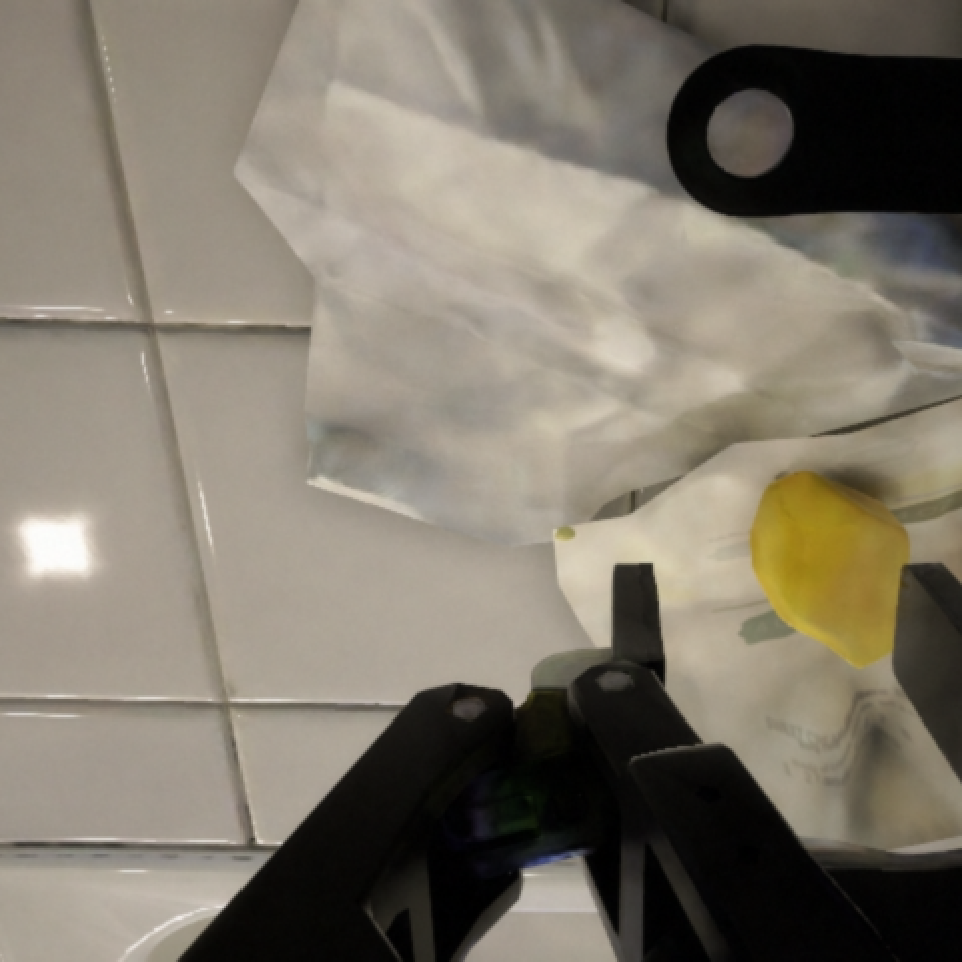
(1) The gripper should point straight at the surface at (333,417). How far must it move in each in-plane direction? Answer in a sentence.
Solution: Aligning the claw with the surface at (333,417) in the end effector's frame takes 9.1 cm to the left and 1.9 cm up.
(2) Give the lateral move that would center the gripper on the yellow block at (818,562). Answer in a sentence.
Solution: In the left-right direction, the yellow block at (818,562) is displaced from the claw by 1.8 cm to the right.
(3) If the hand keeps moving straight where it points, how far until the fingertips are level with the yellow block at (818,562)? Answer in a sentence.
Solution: Along the tool axis, the yellow block at (818,562) sits beyond the tool tip by 3.9 cm.
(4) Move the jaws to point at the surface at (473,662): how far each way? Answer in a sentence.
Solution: To center the surface at (473,662) on the tool axis, the gripper moves 6.4 cm to the left and 5.4 cm down.
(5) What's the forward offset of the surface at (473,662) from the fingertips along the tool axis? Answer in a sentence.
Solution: The approach-axis offset between the TCP and the surface at (473,662) is 7.8 cm.
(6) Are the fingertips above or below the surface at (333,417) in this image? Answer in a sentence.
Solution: In the image, the fingertips are below the surface at (333,417).
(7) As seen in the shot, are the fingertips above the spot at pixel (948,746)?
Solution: Yes.
